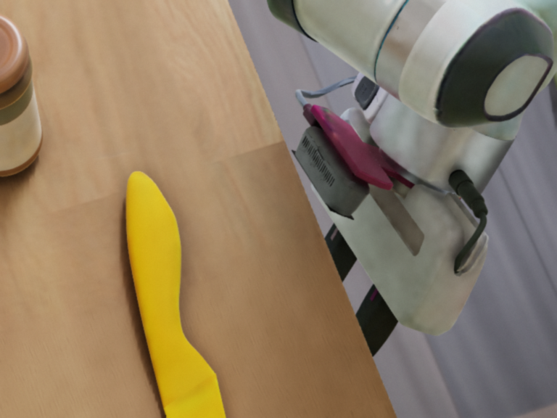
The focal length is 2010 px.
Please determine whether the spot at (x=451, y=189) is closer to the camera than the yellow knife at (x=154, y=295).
no

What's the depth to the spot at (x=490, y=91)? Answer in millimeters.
1215

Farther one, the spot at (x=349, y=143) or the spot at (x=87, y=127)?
spot at (x=349, y=143)

